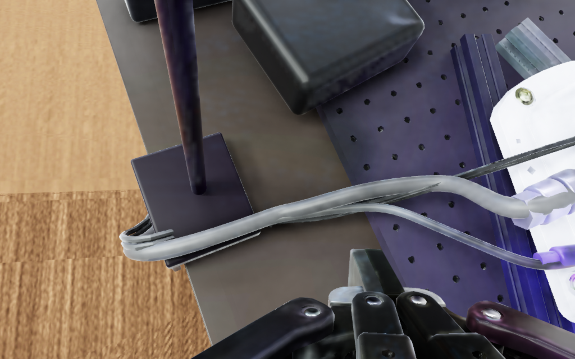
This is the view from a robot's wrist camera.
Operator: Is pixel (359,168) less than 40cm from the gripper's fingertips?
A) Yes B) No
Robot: A) Yes
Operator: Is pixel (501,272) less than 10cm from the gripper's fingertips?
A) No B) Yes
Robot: A) No
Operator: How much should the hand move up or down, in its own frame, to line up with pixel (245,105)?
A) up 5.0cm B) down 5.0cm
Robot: A) up 5.0cm
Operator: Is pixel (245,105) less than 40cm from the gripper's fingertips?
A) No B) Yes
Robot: B) Yes
